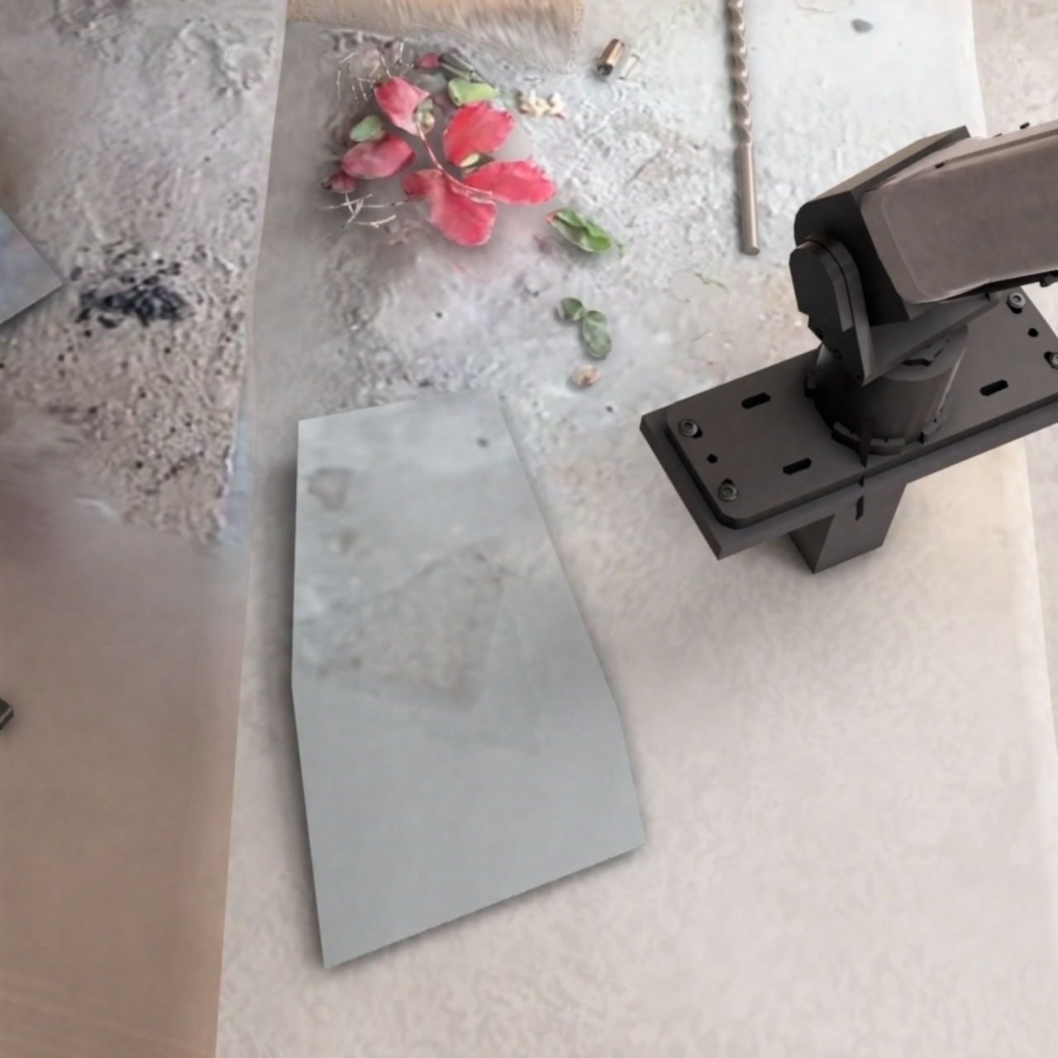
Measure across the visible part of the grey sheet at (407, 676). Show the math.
Real size ~ 15.1 cm
Edge pixels: (292, 698), (590, 642)
Size in pixels = sqrt((590 - 292)**2 + (698 - 642)**2) = 303 px
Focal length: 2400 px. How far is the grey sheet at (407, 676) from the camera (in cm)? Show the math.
Distance = focal length * real size / size in pixels = 2400 * 15.1 / 303 = 119.6 cm
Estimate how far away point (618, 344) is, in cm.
130.7
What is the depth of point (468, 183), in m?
1.32
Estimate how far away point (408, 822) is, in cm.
114.3
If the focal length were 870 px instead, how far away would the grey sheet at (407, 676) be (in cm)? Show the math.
Distance = focal length * real size / size in pixels = 870 * 15.1 / 303 = 43.4 cm
